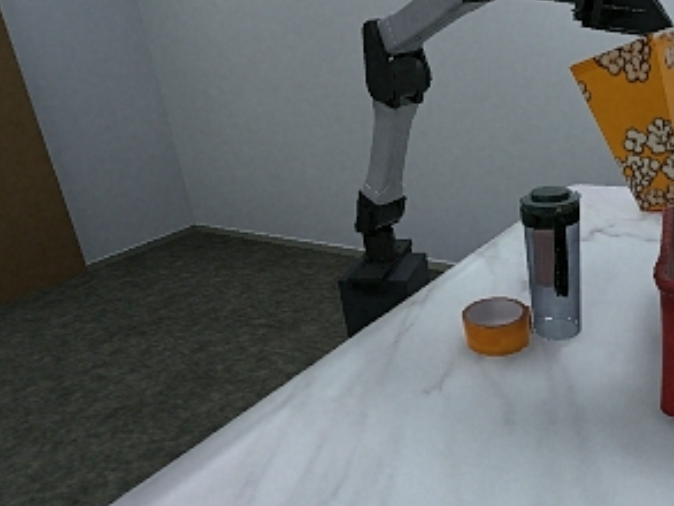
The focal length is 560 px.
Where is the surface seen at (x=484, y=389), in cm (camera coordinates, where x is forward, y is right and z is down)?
(68.8, 18.8, 17.0)

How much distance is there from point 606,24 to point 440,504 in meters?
0.534

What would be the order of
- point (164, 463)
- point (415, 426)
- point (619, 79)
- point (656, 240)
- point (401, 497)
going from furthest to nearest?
point (164, 463) → point (656, 240) → point (415, 426) → point (401, 497) → point (619, 79)

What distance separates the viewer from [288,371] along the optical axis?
2241mm

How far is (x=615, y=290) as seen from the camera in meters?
0.844

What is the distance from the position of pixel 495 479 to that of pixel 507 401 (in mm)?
124

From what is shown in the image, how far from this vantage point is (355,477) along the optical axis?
603 millimetres

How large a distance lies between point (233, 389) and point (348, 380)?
1.516 m

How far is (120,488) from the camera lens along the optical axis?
5.996ft

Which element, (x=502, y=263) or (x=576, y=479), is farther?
(x=502, y=263)

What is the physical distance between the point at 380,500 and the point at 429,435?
0.098m

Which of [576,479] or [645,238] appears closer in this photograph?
[576,479]

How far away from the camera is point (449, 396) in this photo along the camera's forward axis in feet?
2.266

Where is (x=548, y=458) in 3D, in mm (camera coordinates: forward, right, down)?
(560, 220, 210)

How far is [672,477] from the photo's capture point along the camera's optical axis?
0.500 m

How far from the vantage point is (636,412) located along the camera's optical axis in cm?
58.8

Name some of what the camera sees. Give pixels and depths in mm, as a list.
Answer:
- grey bottle (539,219): 688 mm

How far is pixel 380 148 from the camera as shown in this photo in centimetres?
96.9
